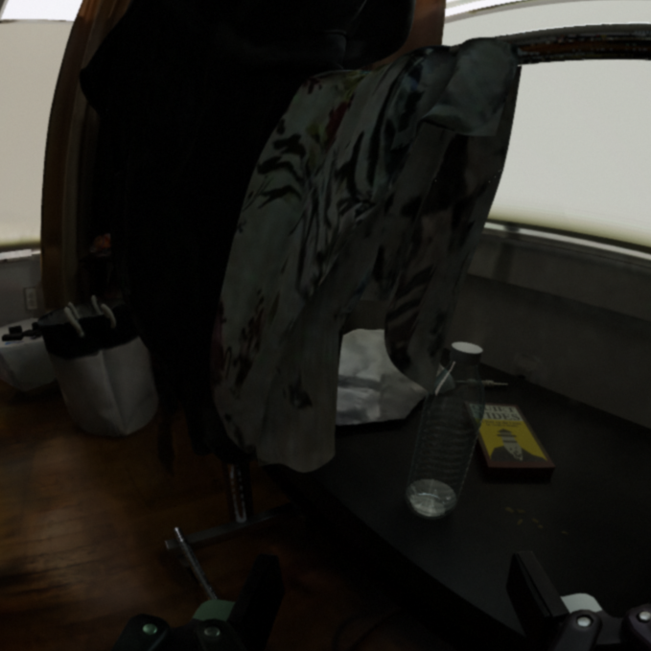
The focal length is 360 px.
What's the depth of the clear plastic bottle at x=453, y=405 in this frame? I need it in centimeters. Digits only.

29.7

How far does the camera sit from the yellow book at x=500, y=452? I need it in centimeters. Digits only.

43.0

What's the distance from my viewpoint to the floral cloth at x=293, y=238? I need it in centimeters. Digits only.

24.9

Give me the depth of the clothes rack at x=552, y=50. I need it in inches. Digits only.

4.5

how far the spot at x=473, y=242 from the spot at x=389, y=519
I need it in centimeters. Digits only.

30.0

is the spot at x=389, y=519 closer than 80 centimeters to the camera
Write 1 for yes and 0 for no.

1

